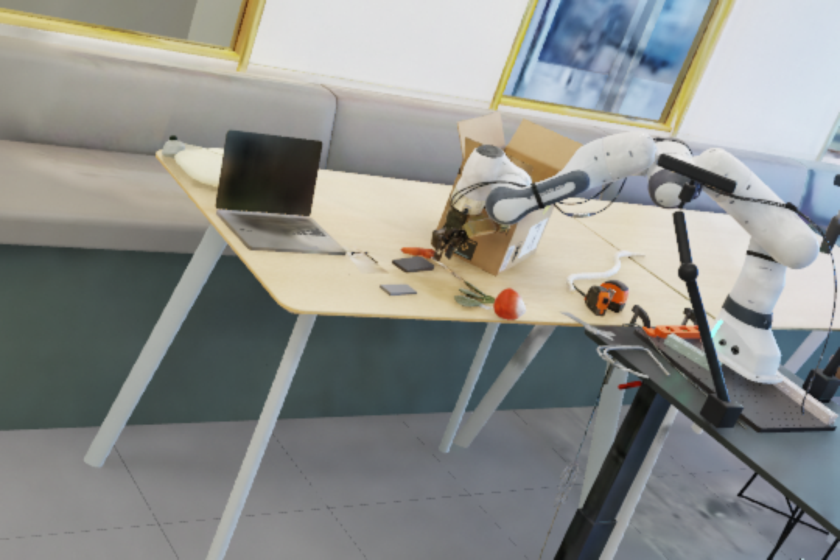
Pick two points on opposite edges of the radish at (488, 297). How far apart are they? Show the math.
True size ≈ 17.5 cm
Edge pixels: (460, 288), (525, 309)
Apparent size = √((525 − 460)² + (309 − 288)²) = 68 px
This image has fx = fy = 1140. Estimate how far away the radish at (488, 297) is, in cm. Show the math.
Depth = focal length × true size ÷ apparent size = 1140 × 17.5 ÷ 68 = 293.4 cm
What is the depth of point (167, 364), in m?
3.786
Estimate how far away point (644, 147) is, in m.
2.720
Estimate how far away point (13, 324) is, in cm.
342.1
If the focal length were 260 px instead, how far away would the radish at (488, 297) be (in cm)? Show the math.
Depth = focal length × true size ÷ apparent size = 260 × 17.5 ÷ 68 = 66.9 cm
